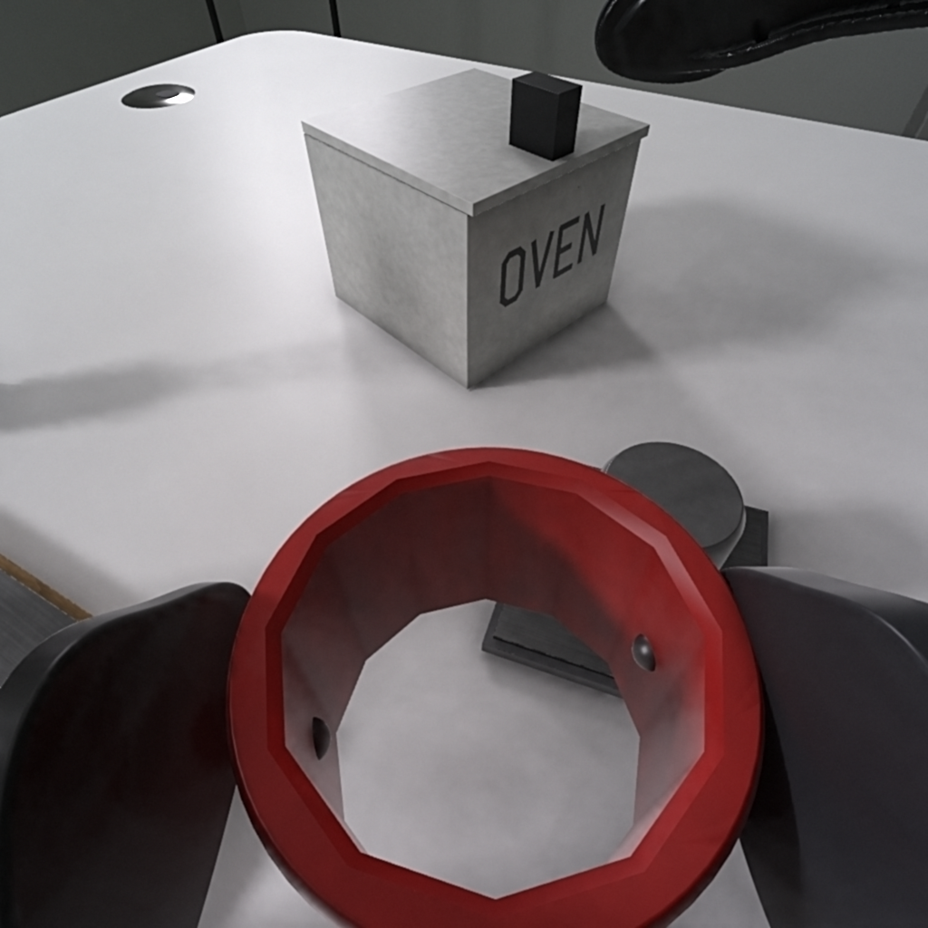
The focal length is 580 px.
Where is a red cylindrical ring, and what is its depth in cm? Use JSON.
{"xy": [423, 516], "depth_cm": 8.9}
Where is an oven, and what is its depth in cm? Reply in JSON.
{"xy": [503, 201], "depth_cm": 22.3}
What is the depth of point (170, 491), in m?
0.245
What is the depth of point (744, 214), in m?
0.402
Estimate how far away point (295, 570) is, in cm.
7.4
